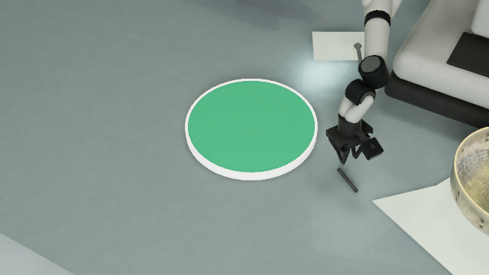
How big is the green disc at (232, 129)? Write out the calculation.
Real span ≈ 37.3 cm
Opposite edges: (184, 129), (317, 129)
Span in pixels = 317 - 184 = 133 px
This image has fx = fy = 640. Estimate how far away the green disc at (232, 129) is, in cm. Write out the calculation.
Distance from the camera = focal length * real span / span in pixels = 640 * 37.3 / 133 = 179.5 cm
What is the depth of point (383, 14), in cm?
157.5
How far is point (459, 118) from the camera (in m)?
1.737
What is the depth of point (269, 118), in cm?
182.9
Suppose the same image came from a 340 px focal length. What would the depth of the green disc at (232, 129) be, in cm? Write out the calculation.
Distance from the camera = focal length * real span / span in pixels = 340 * 37.3 / 133 = 95.4 cm
